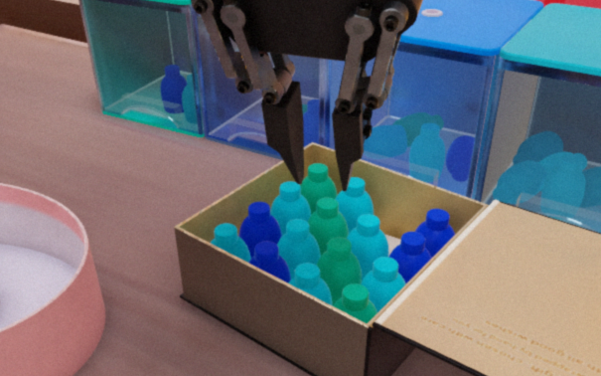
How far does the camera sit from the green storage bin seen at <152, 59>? About 55.1 cm from the camera.
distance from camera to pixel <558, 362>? Roughly 26.1 cm.
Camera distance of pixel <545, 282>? The depth is 30.5 cm.
